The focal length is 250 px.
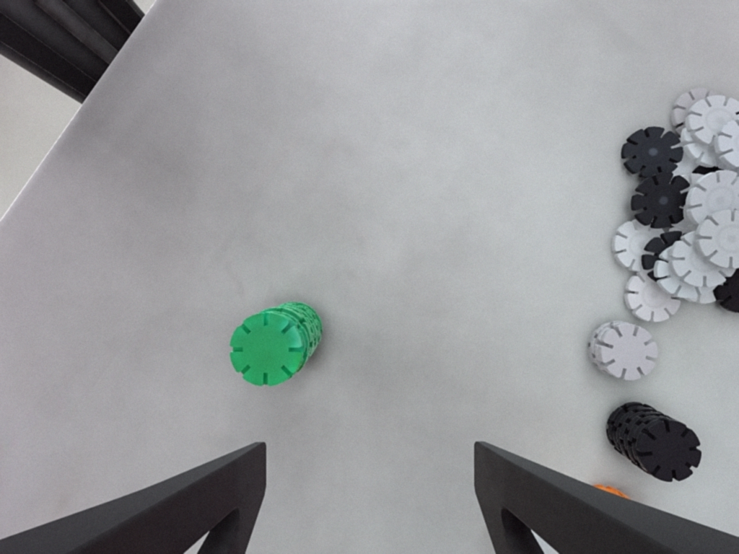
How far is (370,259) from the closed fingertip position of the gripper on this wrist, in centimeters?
10.7

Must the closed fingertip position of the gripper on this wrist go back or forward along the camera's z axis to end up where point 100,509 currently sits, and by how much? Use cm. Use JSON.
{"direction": "back", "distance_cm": 3.7}

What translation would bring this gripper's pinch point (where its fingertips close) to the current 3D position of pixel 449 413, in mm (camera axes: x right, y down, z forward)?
(48, 31, 83)

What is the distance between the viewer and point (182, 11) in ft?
0.529

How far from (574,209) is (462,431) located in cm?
15.3

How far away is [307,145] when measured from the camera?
159mm

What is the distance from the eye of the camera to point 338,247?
157 mm

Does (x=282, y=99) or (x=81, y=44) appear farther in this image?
(x=81, y=44)

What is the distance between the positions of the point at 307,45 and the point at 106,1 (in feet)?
0.599

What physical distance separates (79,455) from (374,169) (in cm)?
25.5

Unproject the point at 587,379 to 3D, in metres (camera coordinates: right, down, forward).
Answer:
(0.133, 0.062, 0.153)

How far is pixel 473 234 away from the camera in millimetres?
156

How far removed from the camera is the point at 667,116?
0.156 metres

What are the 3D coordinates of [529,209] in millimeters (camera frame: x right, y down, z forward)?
(99, -42, 156)

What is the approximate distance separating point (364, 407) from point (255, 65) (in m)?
0.225

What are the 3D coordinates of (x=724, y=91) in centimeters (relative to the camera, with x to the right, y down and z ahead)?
(22.0, -11.5, 15.6)

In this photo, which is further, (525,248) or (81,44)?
(81,44)

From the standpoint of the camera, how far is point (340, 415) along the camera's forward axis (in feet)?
0.508

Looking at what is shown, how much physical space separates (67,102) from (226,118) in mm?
897

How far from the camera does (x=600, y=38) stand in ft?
0.518

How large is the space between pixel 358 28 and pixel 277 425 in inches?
9.99

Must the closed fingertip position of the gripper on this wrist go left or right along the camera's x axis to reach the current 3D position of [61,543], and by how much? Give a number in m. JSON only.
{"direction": "left", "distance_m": 0.034}

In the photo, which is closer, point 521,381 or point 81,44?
point 521,381

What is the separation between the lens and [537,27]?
0.520 ft

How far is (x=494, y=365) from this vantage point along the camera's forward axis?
15.4 centimetres
